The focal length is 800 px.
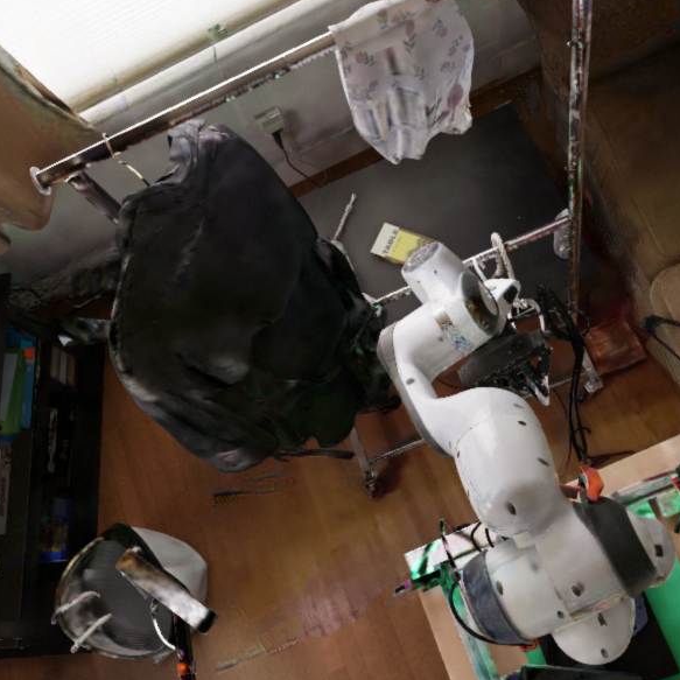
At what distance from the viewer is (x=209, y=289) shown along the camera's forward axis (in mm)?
1199

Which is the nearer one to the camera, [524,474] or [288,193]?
[524,474]

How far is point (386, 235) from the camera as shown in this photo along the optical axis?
2.16 meters

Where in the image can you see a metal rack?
[581,8]

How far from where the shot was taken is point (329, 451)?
191.4 centimetres

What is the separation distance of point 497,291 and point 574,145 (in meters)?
0.31

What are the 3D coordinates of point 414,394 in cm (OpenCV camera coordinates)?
(10.0, 7.3, 107.3)

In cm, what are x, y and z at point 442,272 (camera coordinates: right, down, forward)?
(14.8, -9.7, 115.2)

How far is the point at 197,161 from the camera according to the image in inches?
43.63

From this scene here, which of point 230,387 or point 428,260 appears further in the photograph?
point 230,387

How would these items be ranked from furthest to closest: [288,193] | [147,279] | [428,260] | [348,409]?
1. [348,409]
2. [288,193]
3. [428,260]
4. [147,279]

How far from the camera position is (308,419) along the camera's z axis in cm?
178.2

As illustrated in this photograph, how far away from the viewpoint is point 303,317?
4.836 ft

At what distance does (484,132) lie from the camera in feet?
7.20

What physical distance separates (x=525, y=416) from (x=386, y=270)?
1251mm

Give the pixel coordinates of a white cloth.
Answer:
[388,68]

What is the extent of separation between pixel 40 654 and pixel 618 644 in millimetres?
2138

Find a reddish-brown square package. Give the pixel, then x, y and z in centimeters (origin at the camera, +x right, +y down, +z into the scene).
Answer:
(611, 352), at (79.5, 3.7, 234.0)

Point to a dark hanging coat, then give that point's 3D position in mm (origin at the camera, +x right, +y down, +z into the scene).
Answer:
[258,353], at (-138, 24, 1364)

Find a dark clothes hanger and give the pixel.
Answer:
[647, 326]

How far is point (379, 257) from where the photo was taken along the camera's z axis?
216.0 centimetres

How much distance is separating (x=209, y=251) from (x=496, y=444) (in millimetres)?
540
